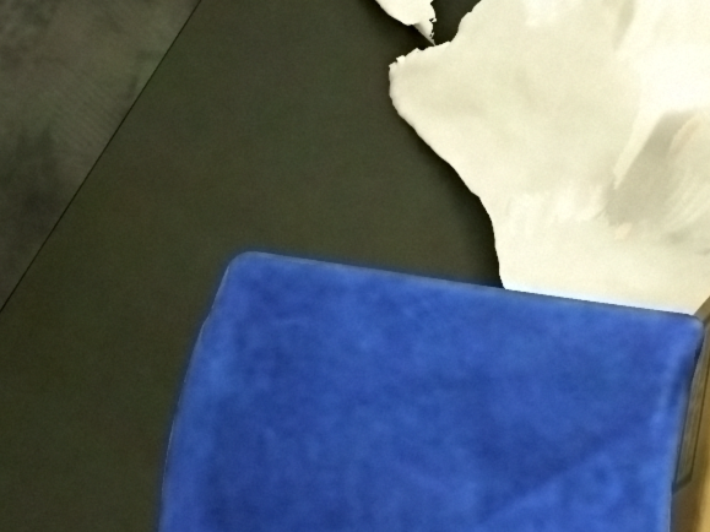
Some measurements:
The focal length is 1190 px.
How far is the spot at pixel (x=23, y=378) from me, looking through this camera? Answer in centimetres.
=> 50.2 cm
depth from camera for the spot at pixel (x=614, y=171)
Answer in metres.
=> 0.478 m
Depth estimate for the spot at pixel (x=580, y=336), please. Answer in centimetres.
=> 15.6 cm
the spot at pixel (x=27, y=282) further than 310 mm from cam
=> yep
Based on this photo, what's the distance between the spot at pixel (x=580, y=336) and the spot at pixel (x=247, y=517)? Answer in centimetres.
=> 5.0 cm
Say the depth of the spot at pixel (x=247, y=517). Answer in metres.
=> 0.150 m
